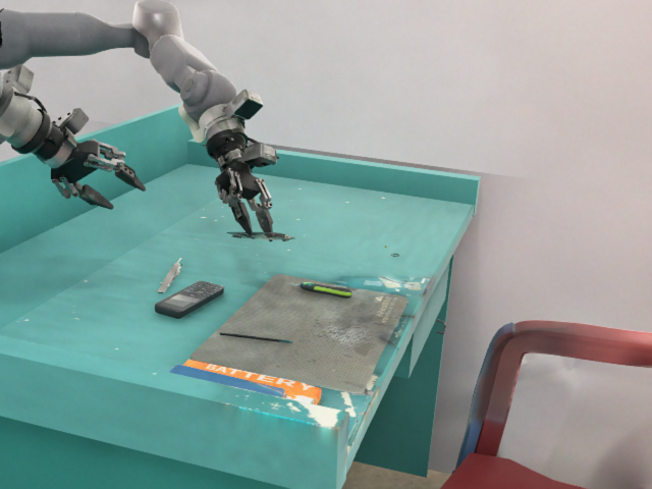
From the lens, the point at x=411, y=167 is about 2.01m away.
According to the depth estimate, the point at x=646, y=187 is 1.87m from the camera.
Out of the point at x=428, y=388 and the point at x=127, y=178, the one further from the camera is the point at x=428, y=388.
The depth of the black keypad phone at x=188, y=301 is 1.30m.
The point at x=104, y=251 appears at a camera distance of 1.53m.
